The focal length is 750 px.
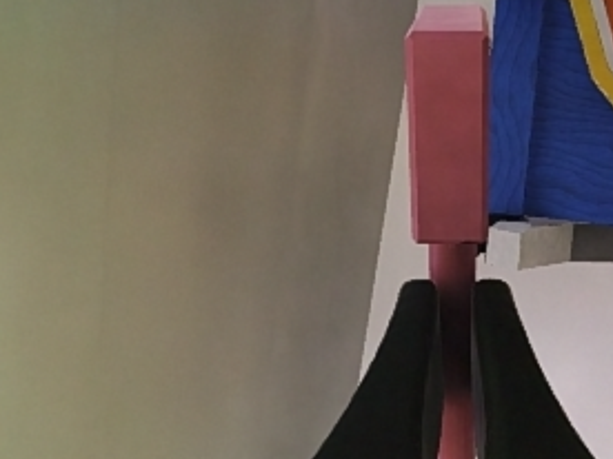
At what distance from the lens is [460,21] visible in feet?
0.341

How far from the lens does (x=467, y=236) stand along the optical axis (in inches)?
4.14

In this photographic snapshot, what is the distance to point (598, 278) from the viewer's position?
0.456 meters

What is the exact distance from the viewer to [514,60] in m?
0.303

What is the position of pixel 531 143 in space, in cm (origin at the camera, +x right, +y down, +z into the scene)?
(9.5, -3.7, 30.9)

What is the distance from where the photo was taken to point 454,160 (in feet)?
0.332

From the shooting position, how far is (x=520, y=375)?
0.099m

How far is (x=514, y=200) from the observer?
0.311 meters

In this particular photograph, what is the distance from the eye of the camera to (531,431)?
0.090m

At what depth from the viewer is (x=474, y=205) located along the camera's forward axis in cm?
10.3

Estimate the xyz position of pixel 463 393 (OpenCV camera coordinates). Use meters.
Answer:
(0.027, 0.029, 0.129)
